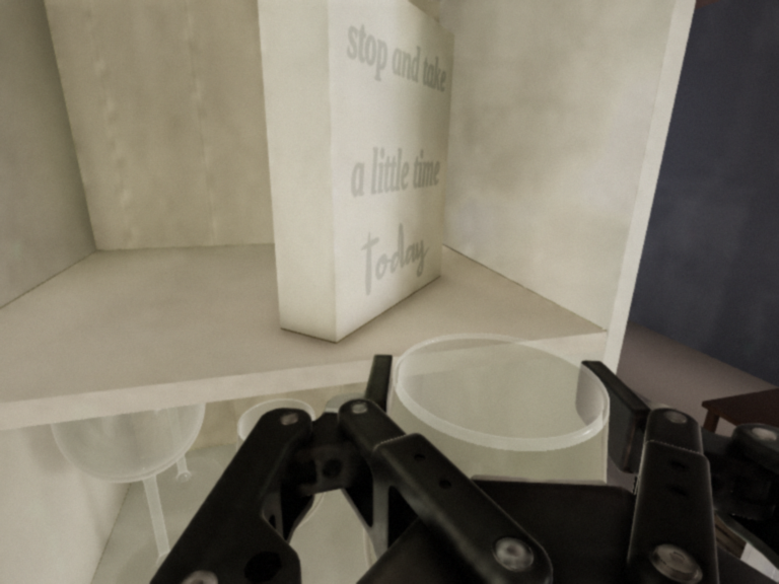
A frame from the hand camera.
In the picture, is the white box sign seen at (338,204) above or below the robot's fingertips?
above
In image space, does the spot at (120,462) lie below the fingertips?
yes
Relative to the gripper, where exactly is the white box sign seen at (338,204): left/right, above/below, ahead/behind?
2.5 in left, 2.5 in up and 1.7 in forward
